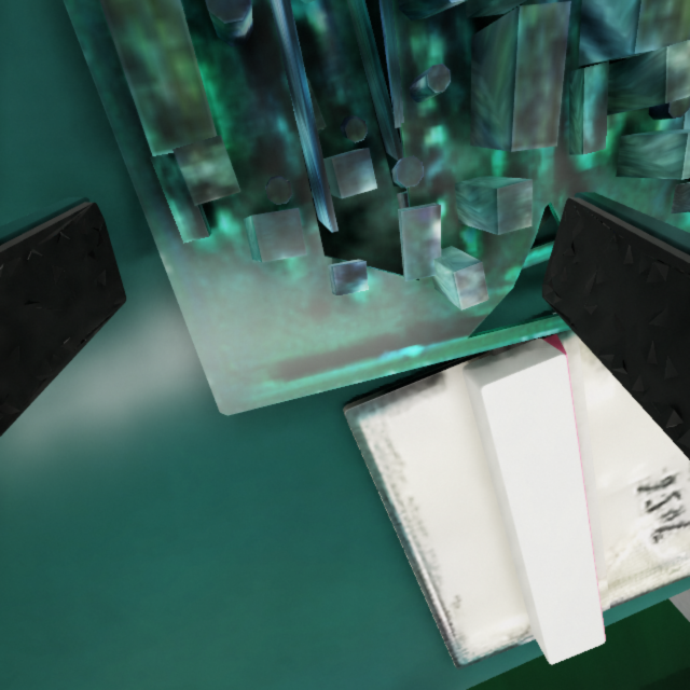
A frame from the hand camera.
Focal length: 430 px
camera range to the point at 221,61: 0.079 m
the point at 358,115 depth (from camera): 0.102 m
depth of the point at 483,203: 0.086 m
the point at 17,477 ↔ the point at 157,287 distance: 0.076 m
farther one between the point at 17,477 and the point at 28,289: the point at 17,477
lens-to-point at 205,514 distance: 0.147 m
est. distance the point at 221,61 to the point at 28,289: 0.053 m
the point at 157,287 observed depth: 0.114 m
